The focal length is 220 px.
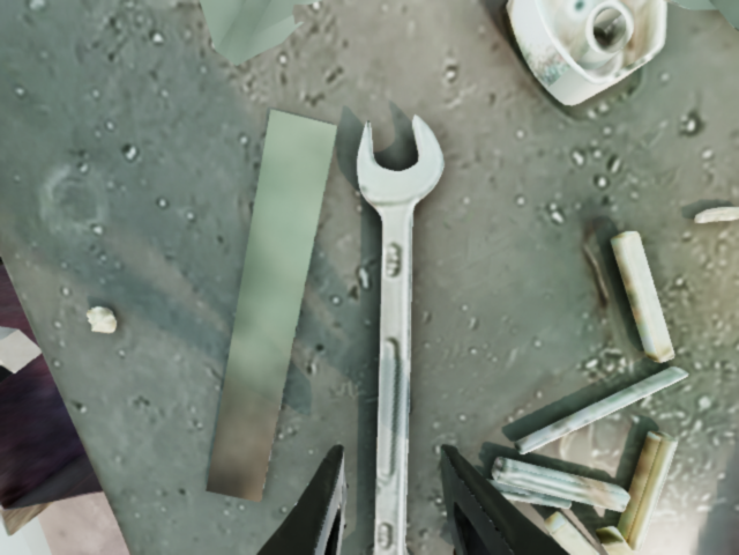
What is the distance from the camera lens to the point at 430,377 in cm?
8.6

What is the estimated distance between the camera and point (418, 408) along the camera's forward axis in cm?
8.7

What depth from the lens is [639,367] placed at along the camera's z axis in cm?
8.5

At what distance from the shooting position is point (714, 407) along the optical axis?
87 millimetres

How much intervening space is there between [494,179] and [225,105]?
0.096 meters

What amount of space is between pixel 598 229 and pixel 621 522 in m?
0.122

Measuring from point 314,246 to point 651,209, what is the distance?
12.2cm

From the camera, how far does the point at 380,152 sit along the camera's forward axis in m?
0.076

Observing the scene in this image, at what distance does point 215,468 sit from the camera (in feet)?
0.292

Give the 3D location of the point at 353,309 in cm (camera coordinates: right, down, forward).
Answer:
(-0.6, 1.2, 8.3)

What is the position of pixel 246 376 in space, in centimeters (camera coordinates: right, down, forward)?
(-4.8, 3.8, 8.4)

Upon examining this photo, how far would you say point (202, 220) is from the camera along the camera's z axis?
7.9cm

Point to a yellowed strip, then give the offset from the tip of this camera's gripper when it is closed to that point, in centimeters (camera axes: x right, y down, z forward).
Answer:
(643,511), offset (10.1, 2.7, 0.9)

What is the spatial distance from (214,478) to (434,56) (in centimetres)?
17.9

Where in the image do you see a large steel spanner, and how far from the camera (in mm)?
[392,463], 82 mm

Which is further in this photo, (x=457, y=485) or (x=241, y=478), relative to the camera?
(x=241, y=478)

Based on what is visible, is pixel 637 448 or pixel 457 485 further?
pixel 637 448

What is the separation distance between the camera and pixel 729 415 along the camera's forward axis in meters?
0.087
